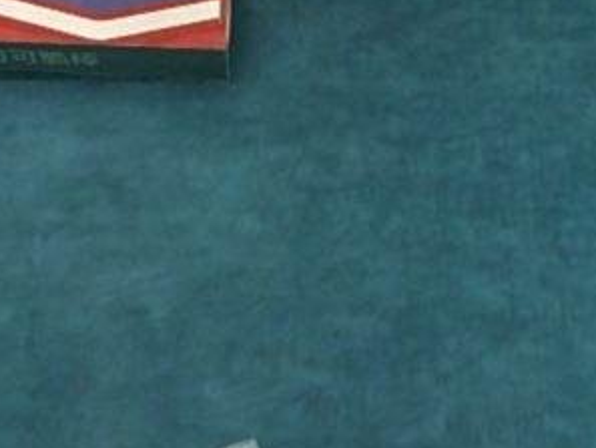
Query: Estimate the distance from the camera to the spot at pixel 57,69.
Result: The spot at pixel 57,69 sits about 295 millimeters away.
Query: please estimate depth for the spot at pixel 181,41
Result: The spot at pixel 181,41 sits about 282 millimeters away.
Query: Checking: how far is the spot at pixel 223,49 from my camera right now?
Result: The depth is 281 millimeters.
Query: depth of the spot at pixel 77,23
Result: The camera is 282 millimeters from the spot at pixel 77,23.
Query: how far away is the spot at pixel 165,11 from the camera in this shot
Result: Approximately 284 millimeters.
